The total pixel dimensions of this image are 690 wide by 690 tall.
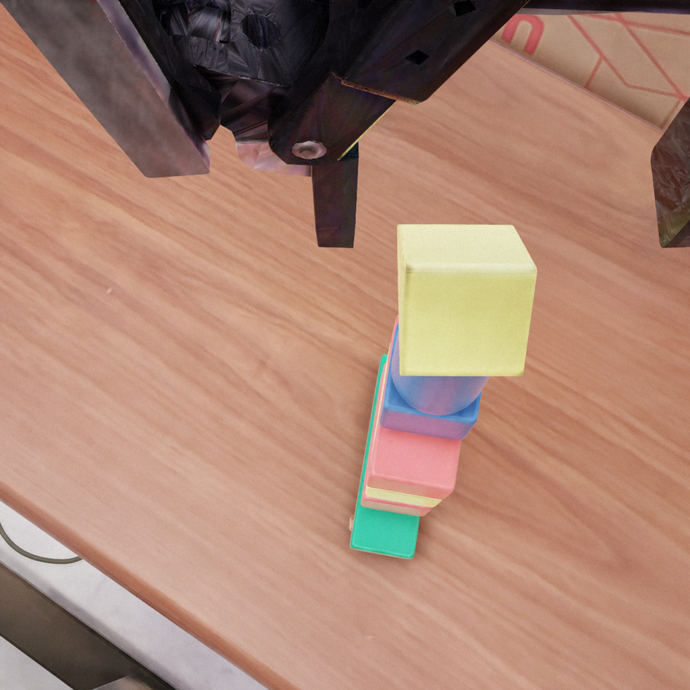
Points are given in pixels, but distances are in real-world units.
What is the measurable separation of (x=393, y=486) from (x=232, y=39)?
20.5 centimetres

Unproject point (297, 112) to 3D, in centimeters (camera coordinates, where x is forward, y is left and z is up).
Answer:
(10.7, 0.6, 3.0)

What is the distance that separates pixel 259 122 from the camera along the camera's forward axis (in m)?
0.12

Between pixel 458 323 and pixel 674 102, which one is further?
pixel 674 102

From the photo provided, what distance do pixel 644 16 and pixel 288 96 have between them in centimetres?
37.5

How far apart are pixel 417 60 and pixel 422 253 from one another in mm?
97

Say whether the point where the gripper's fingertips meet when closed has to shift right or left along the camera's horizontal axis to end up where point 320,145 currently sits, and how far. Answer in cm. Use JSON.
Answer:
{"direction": "left", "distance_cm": 3.5}

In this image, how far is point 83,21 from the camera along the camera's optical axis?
0.274 feet

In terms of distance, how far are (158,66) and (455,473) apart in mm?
206

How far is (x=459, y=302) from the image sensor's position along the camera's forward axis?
18.4 centimetres

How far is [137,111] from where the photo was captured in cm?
9.9

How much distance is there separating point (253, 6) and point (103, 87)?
29mm

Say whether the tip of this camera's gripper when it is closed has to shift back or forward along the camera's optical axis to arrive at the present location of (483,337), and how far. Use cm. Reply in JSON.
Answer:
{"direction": "forward", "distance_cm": 2.0}

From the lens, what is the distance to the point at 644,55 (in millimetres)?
434

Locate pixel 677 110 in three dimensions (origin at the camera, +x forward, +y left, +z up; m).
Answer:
(0.448, -0.182, 0.128)

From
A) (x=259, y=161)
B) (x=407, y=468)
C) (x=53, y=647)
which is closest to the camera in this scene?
(x=259, y=161)

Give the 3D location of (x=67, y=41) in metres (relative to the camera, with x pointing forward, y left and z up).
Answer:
(0.086, 0.029, 0.032)

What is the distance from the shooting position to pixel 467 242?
0.19 metres

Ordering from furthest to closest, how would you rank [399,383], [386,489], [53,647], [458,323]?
[53,647]
[386,489]
[399,383]
[458,323]

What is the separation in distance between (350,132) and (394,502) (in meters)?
0.24

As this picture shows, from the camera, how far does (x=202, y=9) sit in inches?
4.40

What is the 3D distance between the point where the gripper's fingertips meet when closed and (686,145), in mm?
37

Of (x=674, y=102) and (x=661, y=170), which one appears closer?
(x=661, y=170)

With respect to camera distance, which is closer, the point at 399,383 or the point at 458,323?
the point at 458,323

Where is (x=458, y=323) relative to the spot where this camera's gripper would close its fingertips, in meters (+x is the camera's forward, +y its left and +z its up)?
(0.019, 0.006, -0.022)

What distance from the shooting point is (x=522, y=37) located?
1.530 ft

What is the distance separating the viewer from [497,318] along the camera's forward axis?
18.6 cm
